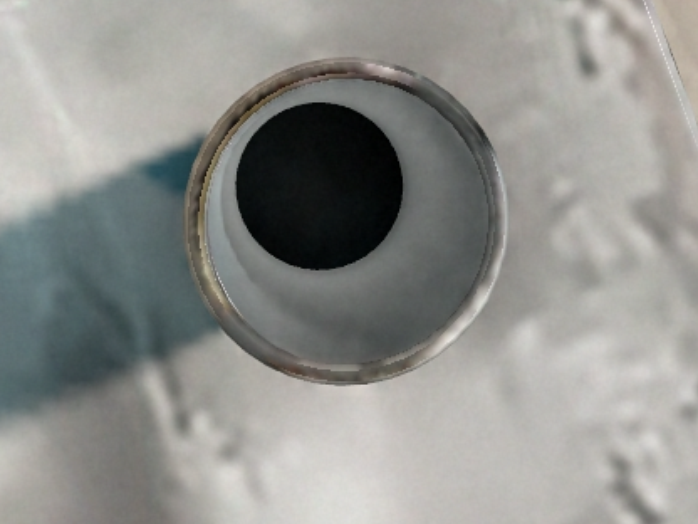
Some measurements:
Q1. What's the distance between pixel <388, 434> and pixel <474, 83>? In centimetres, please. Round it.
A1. ~4 centimetres

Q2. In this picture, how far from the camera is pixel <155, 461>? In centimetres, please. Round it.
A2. It's roughly 17 centimetres from the lens.

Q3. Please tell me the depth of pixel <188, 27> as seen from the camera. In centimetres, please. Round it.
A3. 16 centimetres from the camera.

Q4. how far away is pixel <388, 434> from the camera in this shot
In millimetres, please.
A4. 170 millimetres.

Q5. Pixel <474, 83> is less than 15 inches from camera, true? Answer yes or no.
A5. Yes

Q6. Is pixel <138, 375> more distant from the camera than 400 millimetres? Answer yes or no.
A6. No

